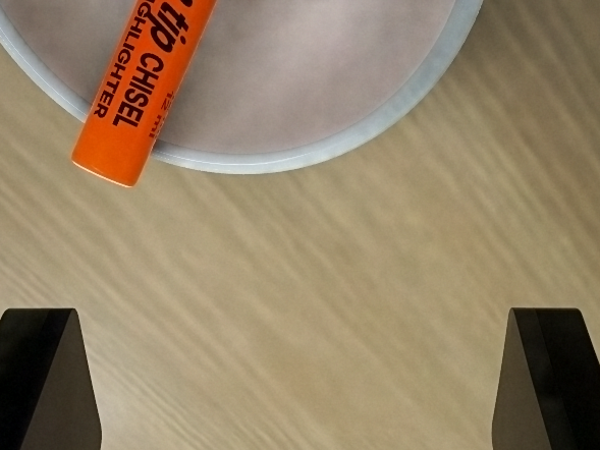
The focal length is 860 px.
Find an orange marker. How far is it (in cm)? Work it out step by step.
Pixel: (132, 115)
Opposite edges: (109, 67), (175, 96)
Size in the image = sqrt((175 - 109)^2 + (96 - 67)^2) = 72 px
True size: about 1.8 cm
Depth = focal length * true size / size in the image = 860 * 1.8 / 72 = 21.5 cm
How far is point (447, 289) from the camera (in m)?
0.325
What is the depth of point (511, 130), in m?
0.283
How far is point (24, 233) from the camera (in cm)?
33.7
